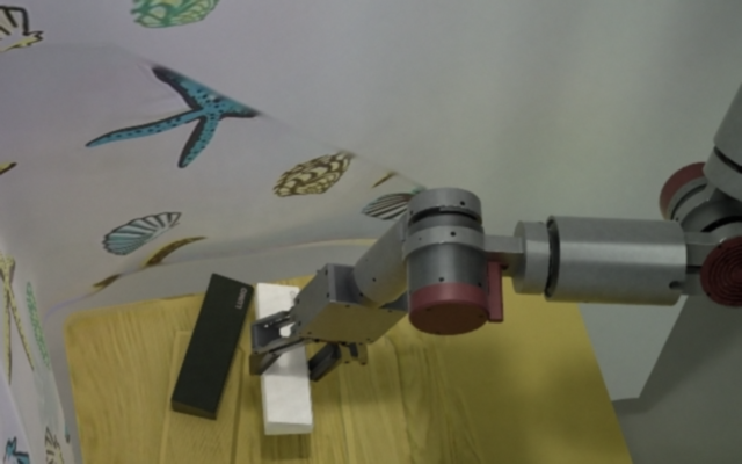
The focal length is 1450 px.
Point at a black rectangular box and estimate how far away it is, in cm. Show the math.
Pixel: (219, 355)
Opposite edges: (191, 415), (235, 280)
Span in the image = √((235 - 191)² + (415 - 280)²) = 142 px
Real span ≈ 16.1 cm
Depth = focal length × real span / span in the image = 1450 × 16.1 / 142 = 164.4 cm
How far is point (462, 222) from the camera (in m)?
1.176
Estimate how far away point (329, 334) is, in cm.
137.2
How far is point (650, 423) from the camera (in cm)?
238.9
